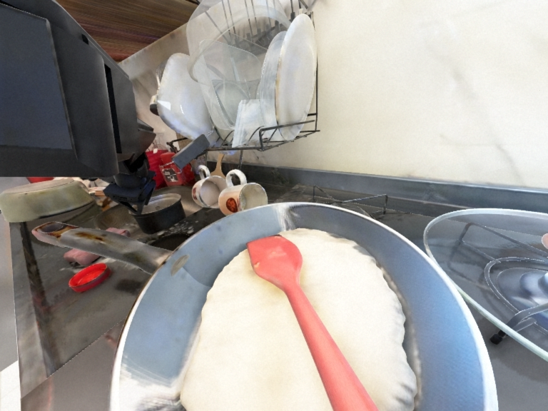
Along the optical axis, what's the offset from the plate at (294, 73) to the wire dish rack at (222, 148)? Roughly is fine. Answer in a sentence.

Relative to the camera, the wire dish rack at (222, 148) is deeper than the plate at (294, 73) by 7 centimetres.

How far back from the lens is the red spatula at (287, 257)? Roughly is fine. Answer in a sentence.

The picture puts the red spatula at (287, 257) at a depth of 19 centimetres.

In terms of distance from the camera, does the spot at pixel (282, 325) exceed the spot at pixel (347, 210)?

no

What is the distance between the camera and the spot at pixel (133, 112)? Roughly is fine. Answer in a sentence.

In camera coordinates, the spot at pixel (133, 112) has a depth of 22 centimetres.

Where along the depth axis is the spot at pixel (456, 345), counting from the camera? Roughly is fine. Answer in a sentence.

The spot at pixel (456, 345) appears at a camera distance of 11 centimetres.

